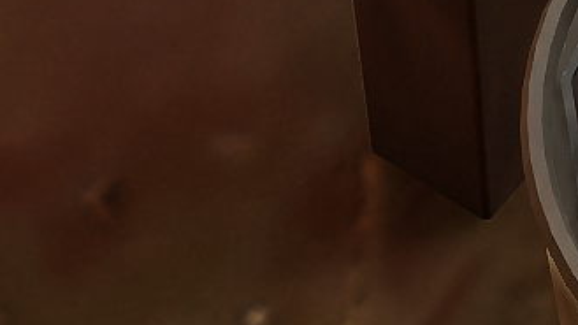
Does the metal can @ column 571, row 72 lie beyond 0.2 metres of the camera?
Yep.
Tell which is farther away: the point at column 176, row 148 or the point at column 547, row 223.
point at column 176, row 148
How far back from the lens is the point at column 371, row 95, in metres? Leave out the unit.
0.54
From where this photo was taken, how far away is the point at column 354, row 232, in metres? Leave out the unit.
0.55
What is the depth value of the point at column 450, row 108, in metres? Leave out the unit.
0.52
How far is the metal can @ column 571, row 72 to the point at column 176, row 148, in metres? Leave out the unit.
0.18
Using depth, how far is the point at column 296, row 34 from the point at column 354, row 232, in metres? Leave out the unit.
0.05
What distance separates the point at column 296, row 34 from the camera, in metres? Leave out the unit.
0.58
